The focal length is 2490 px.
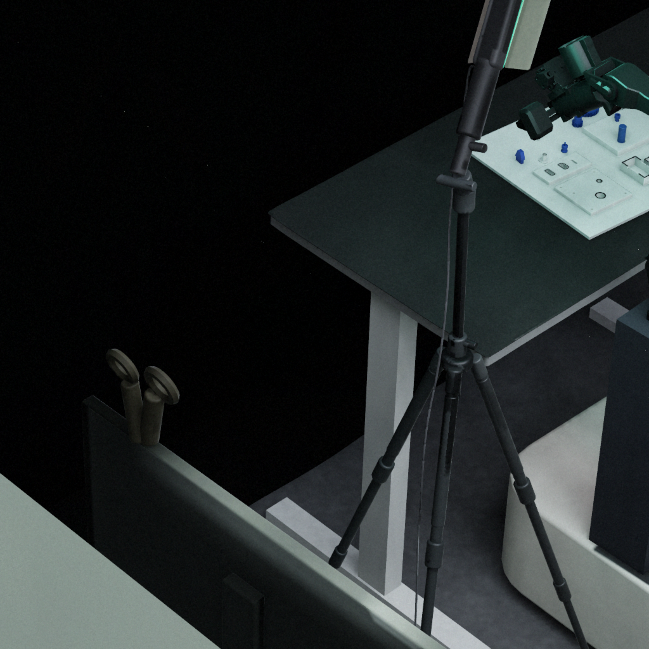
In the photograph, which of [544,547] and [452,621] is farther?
[452,621]

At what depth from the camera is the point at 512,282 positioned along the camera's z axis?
4.707 metres

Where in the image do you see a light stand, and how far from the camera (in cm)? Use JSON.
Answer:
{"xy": [503, 25], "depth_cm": 413.3}

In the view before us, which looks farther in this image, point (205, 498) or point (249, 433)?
point (249, 433)

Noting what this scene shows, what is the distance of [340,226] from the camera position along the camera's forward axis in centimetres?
483.3

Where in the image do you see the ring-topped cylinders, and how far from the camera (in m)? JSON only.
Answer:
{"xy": [151, 409], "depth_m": 3.632}

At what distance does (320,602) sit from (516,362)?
2420 millimetres

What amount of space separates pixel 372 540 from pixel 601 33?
1.214m

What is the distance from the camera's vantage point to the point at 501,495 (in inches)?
217.22

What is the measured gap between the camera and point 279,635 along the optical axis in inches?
143.54

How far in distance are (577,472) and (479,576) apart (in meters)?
0.347

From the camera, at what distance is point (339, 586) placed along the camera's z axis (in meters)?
3.474

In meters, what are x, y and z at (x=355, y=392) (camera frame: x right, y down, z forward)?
(0.071, 0.158, 5.766)

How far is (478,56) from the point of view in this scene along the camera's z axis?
4.148m

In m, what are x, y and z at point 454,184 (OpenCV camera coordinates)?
(0.216, -0.232, 4.138)

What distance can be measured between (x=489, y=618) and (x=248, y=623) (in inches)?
65.00

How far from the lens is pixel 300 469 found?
18.254ft

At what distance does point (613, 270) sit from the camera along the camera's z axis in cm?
474.4

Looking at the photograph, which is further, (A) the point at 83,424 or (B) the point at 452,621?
(B) the point at 452,621
